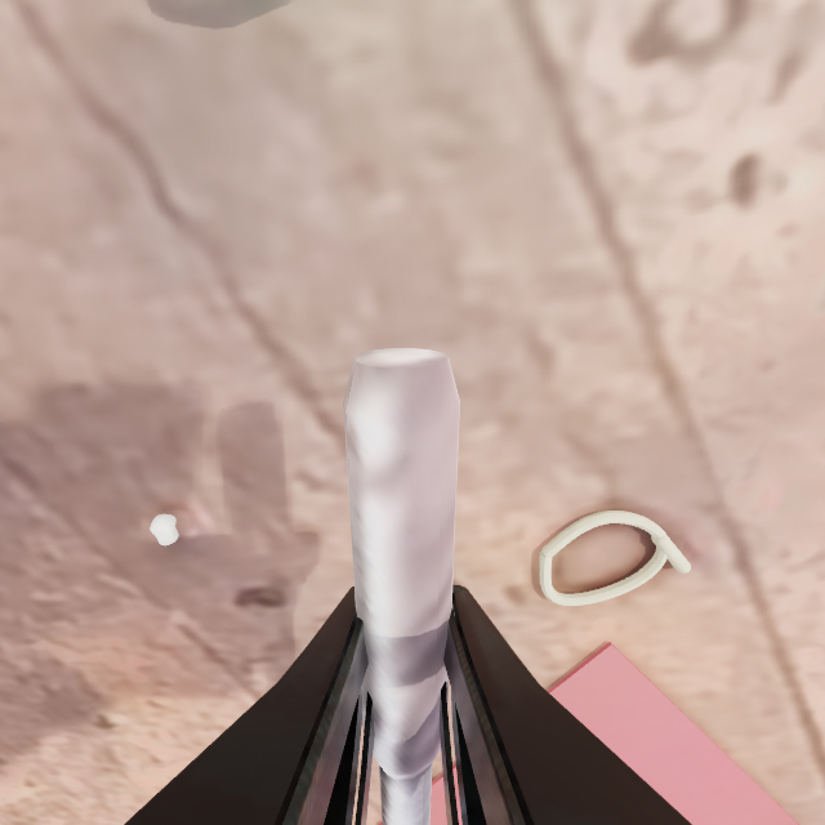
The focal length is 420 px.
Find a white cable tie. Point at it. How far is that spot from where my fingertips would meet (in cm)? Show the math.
Where the fingertips would meet: at (404, 613), depth: about 8.9 cm
White cable tie: at (588, 521), depth: about 14.7 cm
Forward = object depth - fingertip depth = 14.7 - 8.9 = 5.8 cm
Right of the fingertips: about 6.4 cm
Down from the fingertips: about -0.4 cm
Straight-line distance = sqrt(forward^2 + right^2 + down^2) = sqrt(5.8^2 + 6.4^2 + (-0.4)^2) = 8.6 cm
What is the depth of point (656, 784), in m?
0.203
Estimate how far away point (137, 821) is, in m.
0.035
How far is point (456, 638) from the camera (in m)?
0.066
